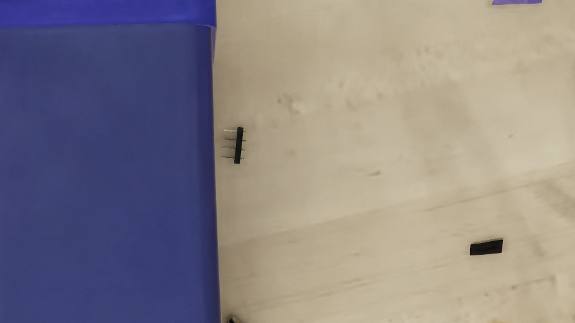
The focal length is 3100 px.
> What distance separates the black offcut @ column 484, row 250 from the camera in centimetres? No need to be exact.
134
> What's the distance to pixel column 67, row 102 from the camera position in centimetres? No need to be exact.
120
> What's the straight distance from pixel column 67, row 102 over to the black offcut @ column 484, row 250 in centimetres? No need to be exact.
23
> Range to pixel column 488, row 23 in centimetres? No need to be exact.
135
> Tell me the distance from the viewpoint to pixel column 574, row 253. Measure in centimetres. No need to be exact.
134
> What depth would a depth sensor at the camera report for pixel column 471, row 271 in centimetres? No need to be exact.
134
